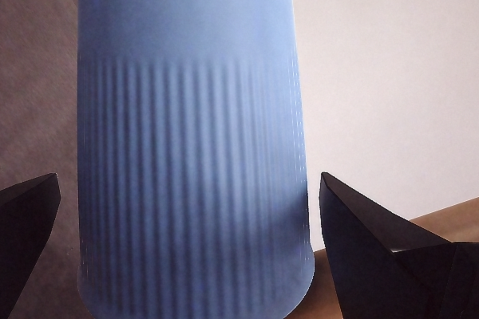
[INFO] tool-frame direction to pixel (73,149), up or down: down
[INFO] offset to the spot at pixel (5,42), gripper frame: 20.5cm left, 0.1cm up, 26.5cm forward
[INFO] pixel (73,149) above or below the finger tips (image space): above
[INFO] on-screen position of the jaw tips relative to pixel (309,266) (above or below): above
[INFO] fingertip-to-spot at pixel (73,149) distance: 31.6cm
